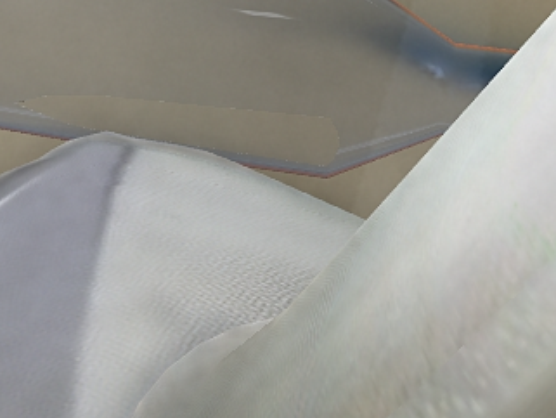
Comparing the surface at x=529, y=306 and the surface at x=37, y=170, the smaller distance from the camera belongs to the surface at x=529, y=306.
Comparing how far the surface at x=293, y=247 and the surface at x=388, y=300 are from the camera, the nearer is the surface at x=388, y=300.
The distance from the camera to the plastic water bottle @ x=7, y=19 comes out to 41.6 cm.
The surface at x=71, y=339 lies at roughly 34.8 cm from the camera.
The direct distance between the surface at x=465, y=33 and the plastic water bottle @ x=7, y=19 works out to 15.8 cm.
